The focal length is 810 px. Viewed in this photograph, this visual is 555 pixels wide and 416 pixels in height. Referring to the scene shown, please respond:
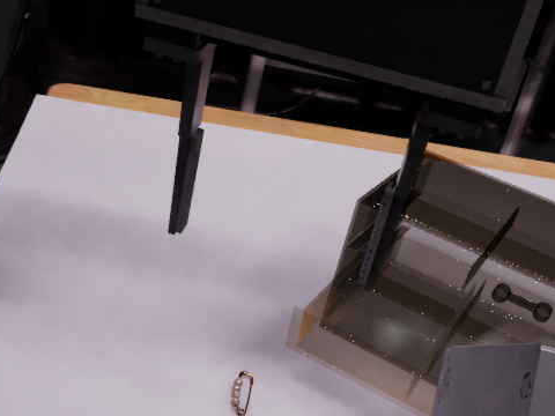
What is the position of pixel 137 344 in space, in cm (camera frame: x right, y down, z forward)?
(-8.9, 8.6, 50.9)

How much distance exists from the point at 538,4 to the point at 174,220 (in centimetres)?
19.6

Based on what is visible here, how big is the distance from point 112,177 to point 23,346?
234 mm

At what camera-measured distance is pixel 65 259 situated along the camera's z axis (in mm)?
572

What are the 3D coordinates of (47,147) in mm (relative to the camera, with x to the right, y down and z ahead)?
(-204, -54, 714)

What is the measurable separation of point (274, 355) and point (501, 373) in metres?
0.37

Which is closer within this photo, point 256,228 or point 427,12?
point 427,12

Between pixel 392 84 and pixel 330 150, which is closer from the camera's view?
pixel 392 84

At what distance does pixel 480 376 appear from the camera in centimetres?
18.6

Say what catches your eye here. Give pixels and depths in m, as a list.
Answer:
- transparent compartment organizer [359, 295]: 0.530 m
- safety pin brooch [237, 386]: 0.488 m

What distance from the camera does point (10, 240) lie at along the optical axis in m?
0.58

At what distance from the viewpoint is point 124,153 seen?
73.7 centimetres

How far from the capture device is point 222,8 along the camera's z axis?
336 mm

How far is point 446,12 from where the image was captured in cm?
31.9

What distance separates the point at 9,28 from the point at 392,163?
1603 mm

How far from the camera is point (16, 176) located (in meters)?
0.66

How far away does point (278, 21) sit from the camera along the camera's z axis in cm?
33.4

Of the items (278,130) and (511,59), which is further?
(278,130)
